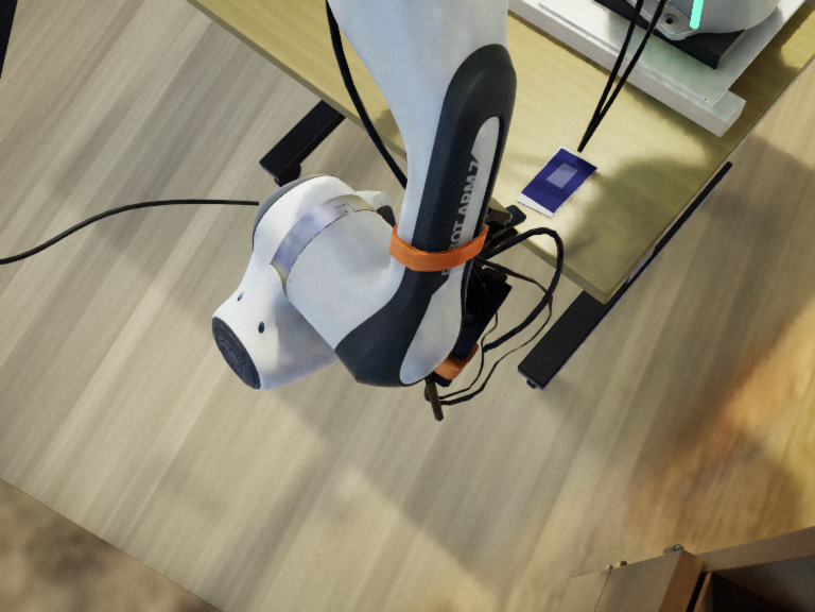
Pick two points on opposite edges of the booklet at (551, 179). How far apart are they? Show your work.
Physical size ≈ 4.9 cm
Endpoints: (540, 170), (570, 196)
Size in pixels = √((570 − 540)² + (196 − 170)²) = 40 px
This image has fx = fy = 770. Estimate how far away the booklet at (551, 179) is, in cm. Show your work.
Distance from the camera = focal length × physical size / size in pixels = 770 × 4.9 / 40 = 94.3 cm
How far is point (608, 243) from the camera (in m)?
0.877
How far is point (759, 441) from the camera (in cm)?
159.0
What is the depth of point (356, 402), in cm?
172.6
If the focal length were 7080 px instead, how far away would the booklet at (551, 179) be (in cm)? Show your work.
Distance from the camera = focal length × physical size / size in pixels = 7080 × 4.9 / 40 = 867.3 cm
